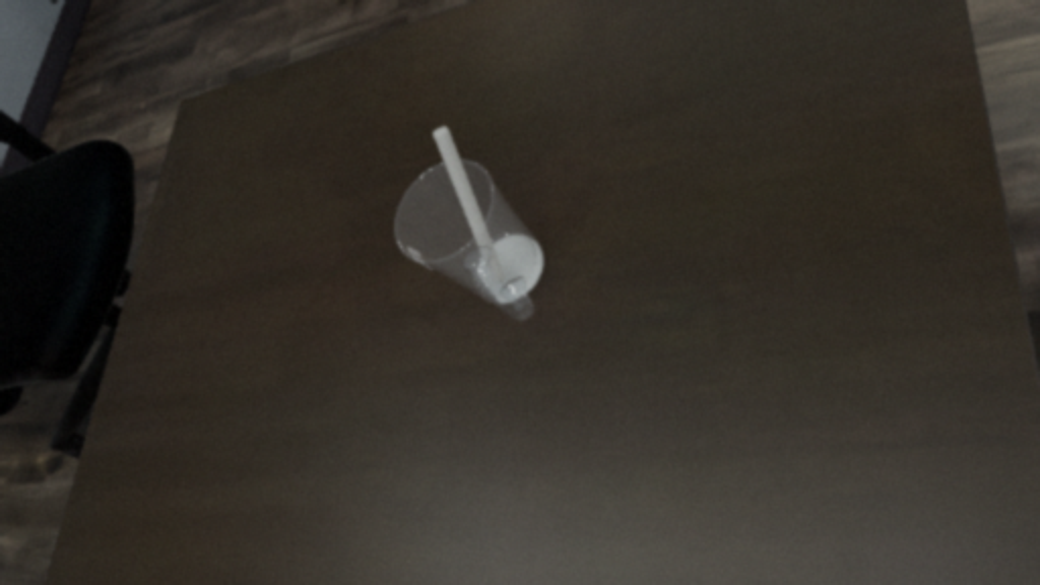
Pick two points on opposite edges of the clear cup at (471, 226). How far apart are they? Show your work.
True size ~ 11.8 cm
Endpoints: (408, 190), (542, 268)
Apparent size = sqrt((542 - 408)**2 + (268 - 190)**2) = 155 px
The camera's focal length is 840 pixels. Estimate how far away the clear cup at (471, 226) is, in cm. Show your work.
Distance = focal length * true size / apparent size = 840 * 11.8 / 155 = 63.9 cm
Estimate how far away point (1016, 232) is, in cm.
125.7
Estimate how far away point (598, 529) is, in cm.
55.7
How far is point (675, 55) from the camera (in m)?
0.687
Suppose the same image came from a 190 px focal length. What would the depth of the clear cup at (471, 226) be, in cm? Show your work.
Distance = focal length * true size / apparent size = 190 * 11.8 / 155 = 14.5 cm
